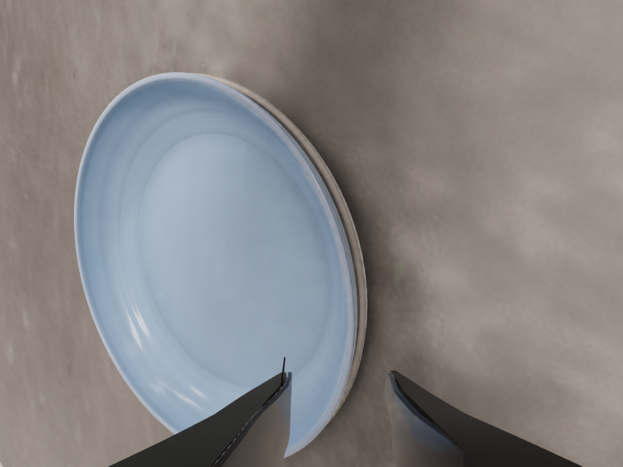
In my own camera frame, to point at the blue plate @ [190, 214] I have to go up.
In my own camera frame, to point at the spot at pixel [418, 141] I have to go up.
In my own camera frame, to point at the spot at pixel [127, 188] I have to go up.
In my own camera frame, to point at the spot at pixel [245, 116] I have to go up.
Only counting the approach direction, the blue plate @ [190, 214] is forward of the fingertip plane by 12 centimeters.
